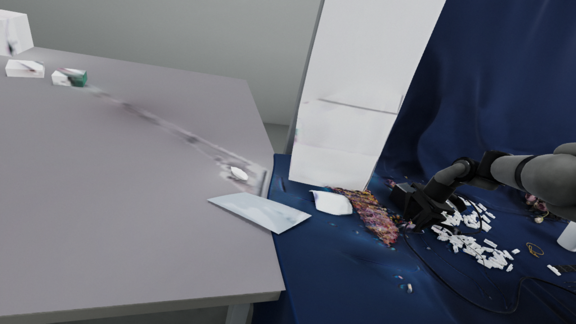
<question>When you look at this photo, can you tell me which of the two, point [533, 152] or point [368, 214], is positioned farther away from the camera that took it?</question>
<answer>point [533, 152]</answer>
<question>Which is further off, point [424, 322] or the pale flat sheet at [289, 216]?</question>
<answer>pale flat sheet at [289, 216]</answer>
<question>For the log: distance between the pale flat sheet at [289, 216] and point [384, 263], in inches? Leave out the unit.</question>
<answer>9.2</answer>
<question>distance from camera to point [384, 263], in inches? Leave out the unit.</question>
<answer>24.0</answer>
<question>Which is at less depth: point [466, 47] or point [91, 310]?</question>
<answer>point [91, 310]</answer>
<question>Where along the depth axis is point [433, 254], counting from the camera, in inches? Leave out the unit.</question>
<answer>26.5</answer>
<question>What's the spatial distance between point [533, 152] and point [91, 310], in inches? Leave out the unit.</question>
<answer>54.1</answer>
